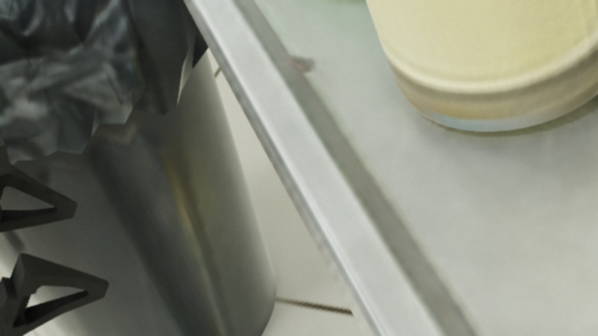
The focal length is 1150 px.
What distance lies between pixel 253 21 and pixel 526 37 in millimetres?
132

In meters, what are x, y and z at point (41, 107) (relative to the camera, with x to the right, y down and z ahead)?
(-0.222, -0.052, 0.987)

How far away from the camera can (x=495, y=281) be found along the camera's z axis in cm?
30.8

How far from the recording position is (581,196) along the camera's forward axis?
320 millimetres

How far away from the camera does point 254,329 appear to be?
140.8 centimetres

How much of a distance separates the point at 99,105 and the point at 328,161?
0.680 metres

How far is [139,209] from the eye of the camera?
1165 millimetres

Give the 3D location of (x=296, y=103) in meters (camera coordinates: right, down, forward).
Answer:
(-0.001, -0.021, 0.377)

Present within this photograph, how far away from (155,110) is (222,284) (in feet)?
1.128

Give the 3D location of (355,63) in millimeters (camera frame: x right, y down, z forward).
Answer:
(19, -36, 395)

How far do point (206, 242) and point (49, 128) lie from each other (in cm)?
30.1

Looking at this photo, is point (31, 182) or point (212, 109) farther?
point (212, 109)

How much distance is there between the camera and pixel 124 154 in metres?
1.108

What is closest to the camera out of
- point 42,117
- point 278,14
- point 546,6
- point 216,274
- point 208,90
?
point 546,6

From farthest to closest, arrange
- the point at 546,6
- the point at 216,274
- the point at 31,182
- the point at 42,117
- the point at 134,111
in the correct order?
the point at 216,274 → the point at 134,111 → the point at 42,117 → the point at 31,182 → the point at 546,6

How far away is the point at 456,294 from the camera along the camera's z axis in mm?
308

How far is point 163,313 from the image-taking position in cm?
128.3

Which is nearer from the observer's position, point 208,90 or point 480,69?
point 480,69

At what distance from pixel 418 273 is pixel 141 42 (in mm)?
719

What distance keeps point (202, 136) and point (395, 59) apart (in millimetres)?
853

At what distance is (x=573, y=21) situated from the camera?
32.0cm

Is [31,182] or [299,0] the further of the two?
[31,182]

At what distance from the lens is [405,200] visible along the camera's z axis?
34.0 centimetres
